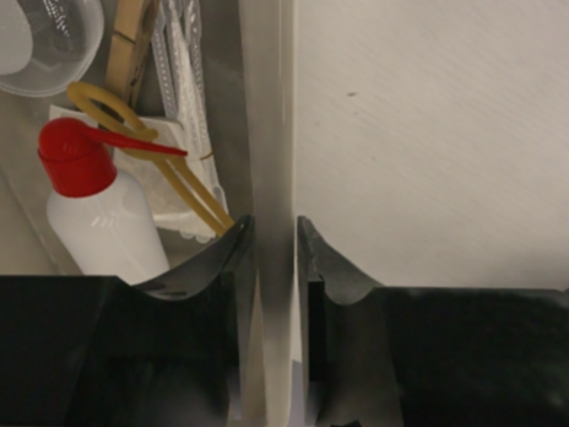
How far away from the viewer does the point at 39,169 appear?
10.08 inches

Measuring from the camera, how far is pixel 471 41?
207 millimetres

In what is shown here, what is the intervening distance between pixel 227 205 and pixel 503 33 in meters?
0.217

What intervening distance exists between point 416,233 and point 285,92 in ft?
0.790

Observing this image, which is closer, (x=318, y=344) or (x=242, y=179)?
(x=318, y=344)

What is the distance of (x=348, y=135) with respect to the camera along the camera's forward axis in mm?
247

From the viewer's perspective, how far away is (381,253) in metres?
0.310

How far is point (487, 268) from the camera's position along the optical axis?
0.312m

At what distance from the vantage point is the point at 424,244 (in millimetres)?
301

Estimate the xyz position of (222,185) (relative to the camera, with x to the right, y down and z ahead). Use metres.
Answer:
(-0.049, -0.022, 0.273)

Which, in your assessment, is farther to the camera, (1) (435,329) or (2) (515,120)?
(2) (515,120)

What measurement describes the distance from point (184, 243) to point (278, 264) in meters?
0.212

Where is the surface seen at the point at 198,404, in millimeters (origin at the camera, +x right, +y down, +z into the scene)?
(-17, 38, 69)

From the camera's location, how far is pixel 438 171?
0.259 m

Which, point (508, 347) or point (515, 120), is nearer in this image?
point (508, 347)

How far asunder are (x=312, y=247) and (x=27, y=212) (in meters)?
0.242

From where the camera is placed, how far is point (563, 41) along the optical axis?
204 millimetres
